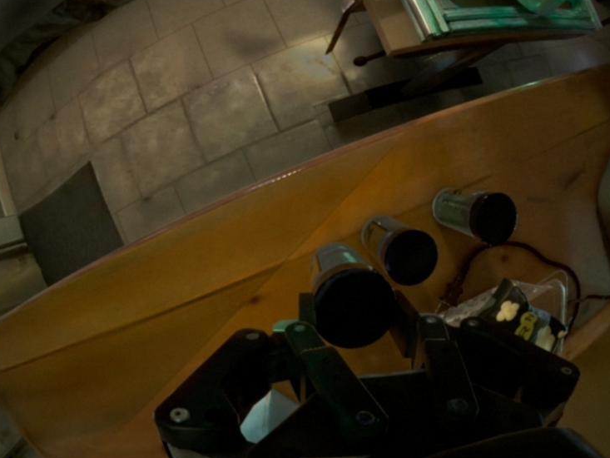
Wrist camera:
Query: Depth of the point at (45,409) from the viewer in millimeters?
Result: 354 millimetres
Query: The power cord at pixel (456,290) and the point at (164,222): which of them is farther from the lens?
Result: the point at (164,222)
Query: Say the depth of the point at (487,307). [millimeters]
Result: 241 millimetres
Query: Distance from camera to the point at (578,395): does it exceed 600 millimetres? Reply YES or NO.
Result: NO
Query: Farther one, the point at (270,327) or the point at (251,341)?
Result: the point at (270,327)
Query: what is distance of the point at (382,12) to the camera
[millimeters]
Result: 389 millimetres
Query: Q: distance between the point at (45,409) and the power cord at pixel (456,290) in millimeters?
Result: 695 millimetres
